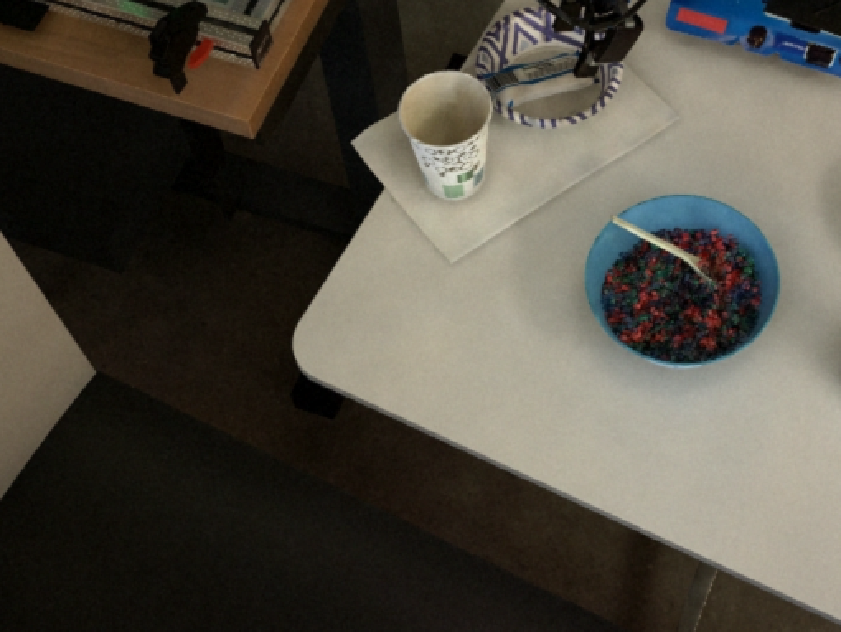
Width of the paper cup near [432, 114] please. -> 0.08 m
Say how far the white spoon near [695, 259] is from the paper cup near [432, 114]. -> 0.29 m
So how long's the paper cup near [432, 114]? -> 0.13 m
